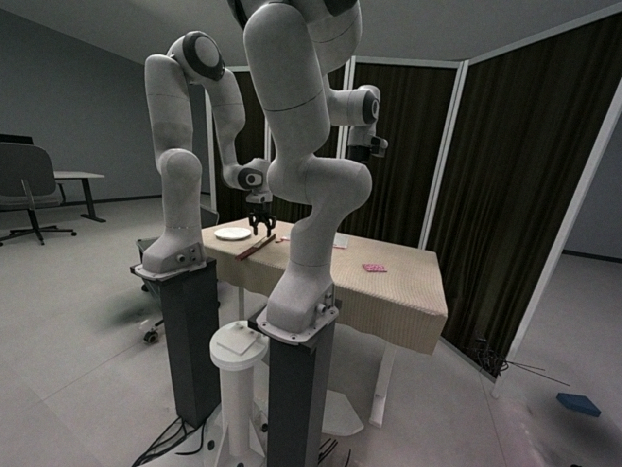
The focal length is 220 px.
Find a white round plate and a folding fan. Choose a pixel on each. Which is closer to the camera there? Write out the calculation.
White round plate: at (226, 233), depth ≈ 119.4 cm
Folding fan: at (257, 247), depth ≈ 101.5 cm
Comparison: 101.5 < 119.4
Closer: folding fan
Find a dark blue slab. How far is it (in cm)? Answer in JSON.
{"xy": [586, 407], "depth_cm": 115.4}
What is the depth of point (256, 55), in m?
0.306
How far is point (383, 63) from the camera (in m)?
1.313
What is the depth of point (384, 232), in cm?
159.8
